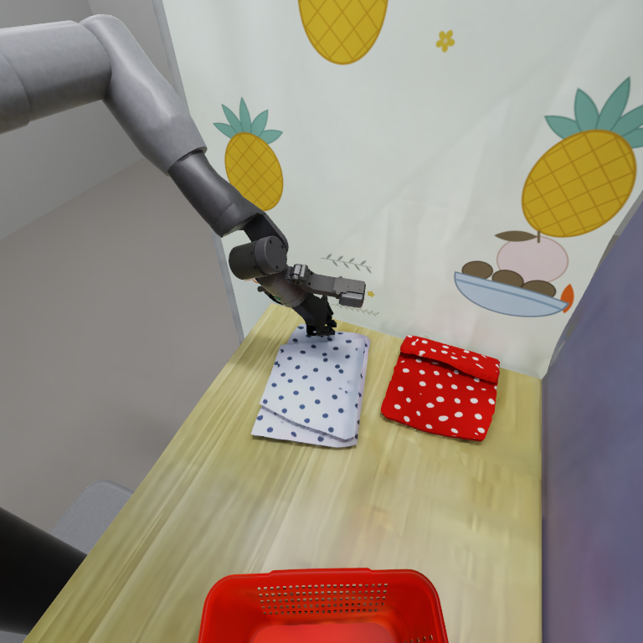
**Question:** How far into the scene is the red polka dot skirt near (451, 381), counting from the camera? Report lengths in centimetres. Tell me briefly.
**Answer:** It's 71.0 cm away.

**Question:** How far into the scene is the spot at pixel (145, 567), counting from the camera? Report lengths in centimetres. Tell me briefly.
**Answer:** It's 51.9 cm away.

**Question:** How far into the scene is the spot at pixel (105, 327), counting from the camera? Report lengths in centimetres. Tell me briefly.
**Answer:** It's 187.2 cm away.

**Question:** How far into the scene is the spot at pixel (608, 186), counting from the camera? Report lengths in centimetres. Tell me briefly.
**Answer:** It's 48.6 cm away.

